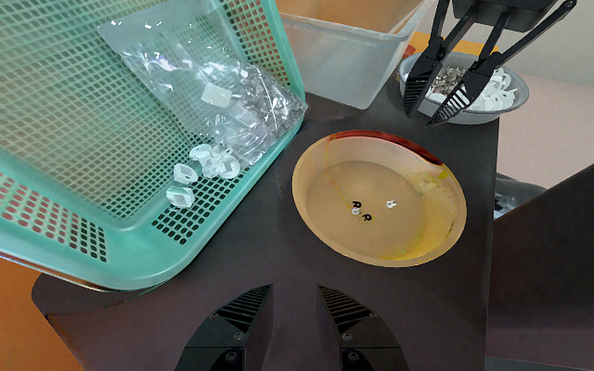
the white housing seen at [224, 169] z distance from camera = 0.322 meters
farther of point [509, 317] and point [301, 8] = Point [301, 8]
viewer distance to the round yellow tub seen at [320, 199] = 0.302 meters
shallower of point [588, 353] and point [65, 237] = Point [65, 237]
